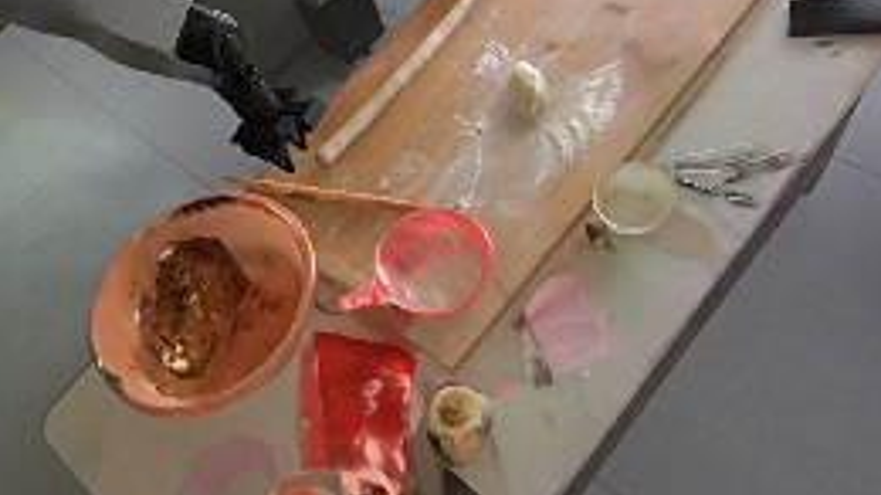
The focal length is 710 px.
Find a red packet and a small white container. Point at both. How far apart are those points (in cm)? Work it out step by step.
Red packet: at (347, 378), depth ≈ 99.2 cm
Small white container: at (628, 184), depth ≈ 102.1 cm
Difference in the image plane ≈ 48.6 cm
Depth difference = 102.1 - 99.2 = 2.9 cm
Distance = sqrt(difference in the image plane^2 + depth difference^2) = sqrt(48.6^2 + 2.9^2) = 48.7 cm
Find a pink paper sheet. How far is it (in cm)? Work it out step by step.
Position in the image: (547, 317)
Edges: (536, 288), (571, 359)
Size in the image = sqrt((571 - 536)^2 + (359 - 288)^2) = 79 px
True size ≈ 10.8 cm
Depth = focal length * true size / size in the image = 710 * 10.8 / 79 = 97.1 cm
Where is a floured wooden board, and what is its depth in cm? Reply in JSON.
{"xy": [581, 18], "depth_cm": 117.9}
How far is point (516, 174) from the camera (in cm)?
107.2
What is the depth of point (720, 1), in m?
1.115
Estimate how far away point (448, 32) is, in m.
1.234
